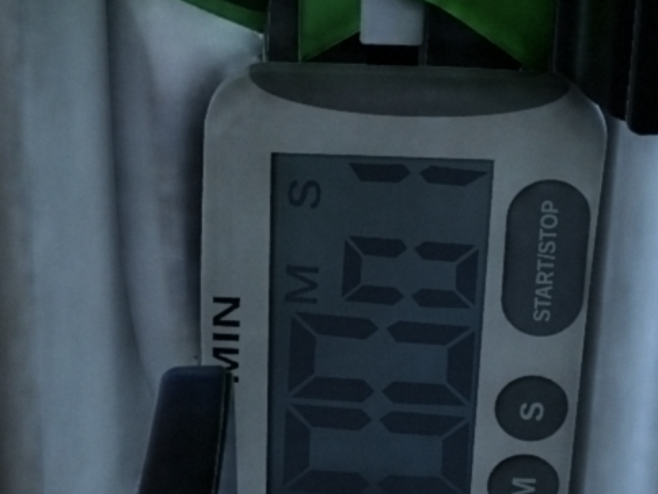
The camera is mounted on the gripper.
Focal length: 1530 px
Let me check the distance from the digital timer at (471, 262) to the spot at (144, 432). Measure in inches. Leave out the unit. 2.8
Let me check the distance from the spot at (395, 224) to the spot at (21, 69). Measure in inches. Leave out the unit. 2.5
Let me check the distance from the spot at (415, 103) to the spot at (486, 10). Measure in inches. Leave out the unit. 0.7
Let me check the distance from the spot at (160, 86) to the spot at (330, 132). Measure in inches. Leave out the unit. 1.2
